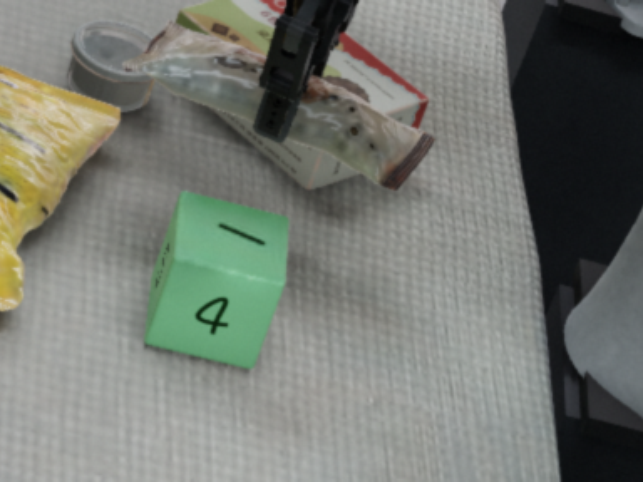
Question: Tell me how far into the scene the green cube at (200, 295) sits, measured from the camera. Reply in plain English.
Answer: The green cube at (200, 295) sits about 6 feet away.

Question: How far is pixel (384, 206) from where the picture was taken? Reply in plain English.
Answer: Its depth is about 7 feet.

Question: How far from pixel (536, 77) is the green cube at (200, 295)? Reply in plain English.
Answer: Just about 2 feet.

Question: Depth reading at pixel (536, 77)? Reply in plain English.
Answer: That's 8 feet.

Question: How much distance separates the camera from pixel (566, 189)? Reply in plain English.
Answer: I'd estimate 8 feet.

Question: Give me the depth of pixel (213, 136). Reply in plain English.
Answer: About 7 feet from the camera.

Question: what depth is pixel (531, 153) at
Reply in plain English.
Answer: Approximately 8 feet.

